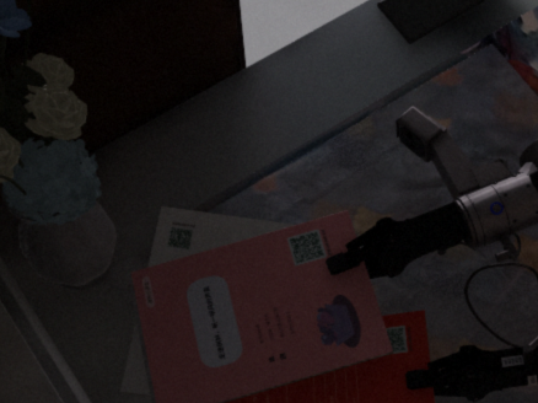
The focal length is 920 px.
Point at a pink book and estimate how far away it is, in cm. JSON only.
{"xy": [286, 310], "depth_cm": 93.2}
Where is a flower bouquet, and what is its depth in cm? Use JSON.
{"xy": [37, 172], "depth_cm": 81.6}
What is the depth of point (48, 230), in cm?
89.1
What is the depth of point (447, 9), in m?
1.17
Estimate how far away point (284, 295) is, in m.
0.94
